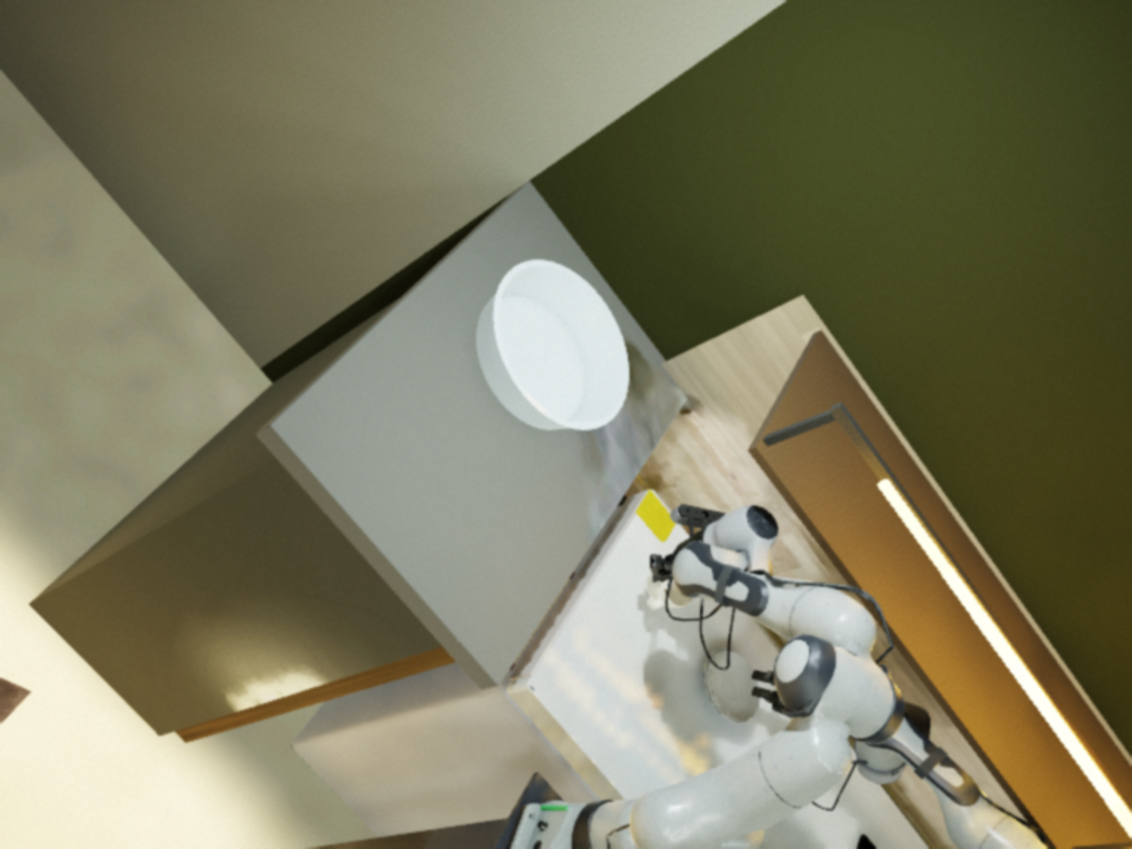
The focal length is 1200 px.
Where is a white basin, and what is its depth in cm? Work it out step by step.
Location: (547, 354)
Endpoints: (495, 294), (616, 414)
Apparent size = √((616 − 495)² + (414 − 294)²) = 170 px
Actual size ≈ 31.5 cm
Distance = focal length × actual size / apparent size = 1200 × 31.5 / 170 = 222.4 cm
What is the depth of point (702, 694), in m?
2.545
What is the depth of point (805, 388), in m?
2.174
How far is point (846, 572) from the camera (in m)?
2.085
